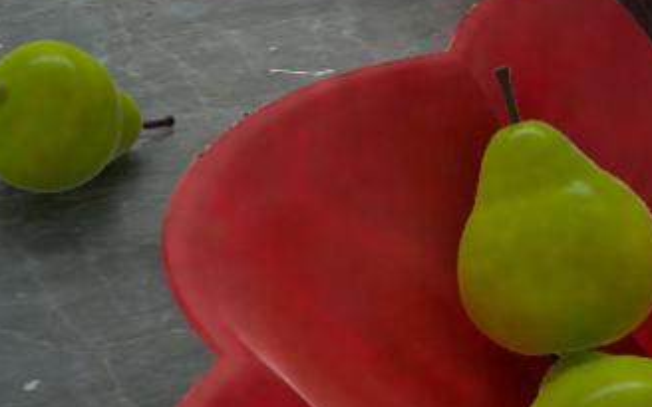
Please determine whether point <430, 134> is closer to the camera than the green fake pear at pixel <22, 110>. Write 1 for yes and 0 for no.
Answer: 1
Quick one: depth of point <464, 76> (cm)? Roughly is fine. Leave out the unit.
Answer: 25
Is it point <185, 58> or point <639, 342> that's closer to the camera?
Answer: point <639, 342>
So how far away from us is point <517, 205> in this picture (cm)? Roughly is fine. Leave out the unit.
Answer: 23
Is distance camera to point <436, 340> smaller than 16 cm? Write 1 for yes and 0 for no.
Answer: 0
